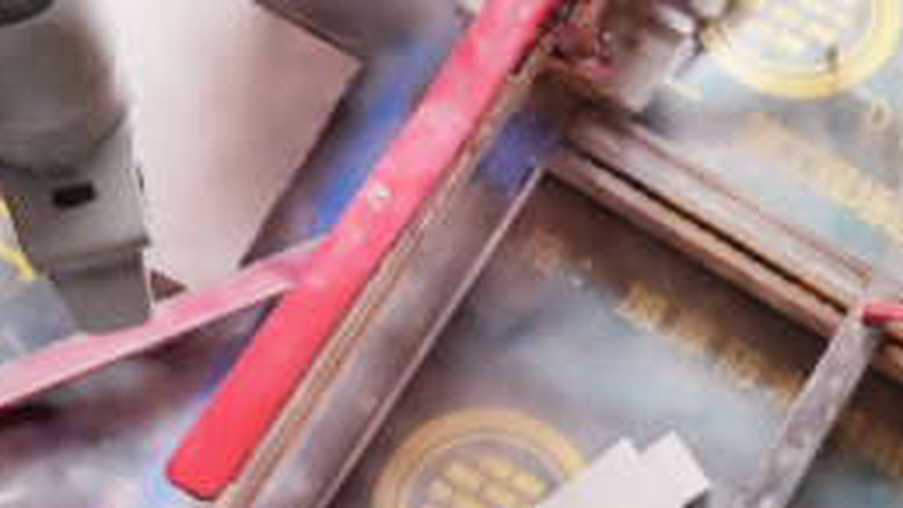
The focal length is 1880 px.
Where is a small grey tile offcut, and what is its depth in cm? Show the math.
Pixel: (677, 481)
Endpoints: (656, 441), (695, 497)
Apparent size = √((695 - 656)² + (497 - 441)²) = 68 px
Physical size ≈ 5.2 cm
Distance = focal length × physical size / apparent size = 1880 × 5.2 / 68 = 143.8 cm
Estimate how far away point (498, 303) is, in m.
1.437
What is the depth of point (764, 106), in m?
1.483
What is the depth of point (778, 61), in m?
1.487
